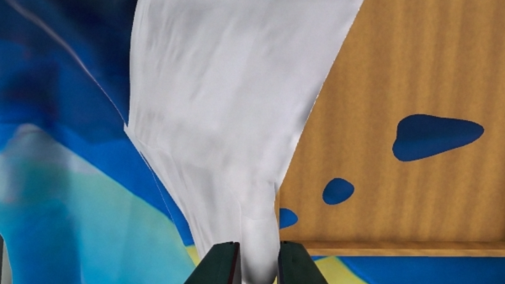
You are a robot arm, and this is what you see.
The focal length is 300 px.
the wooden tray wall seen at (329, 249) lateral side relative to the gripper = right
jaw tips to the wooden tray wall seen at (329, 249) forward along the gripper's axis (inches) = 7.1
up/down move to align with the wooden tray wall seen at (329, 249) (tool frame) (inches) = 5.0 down
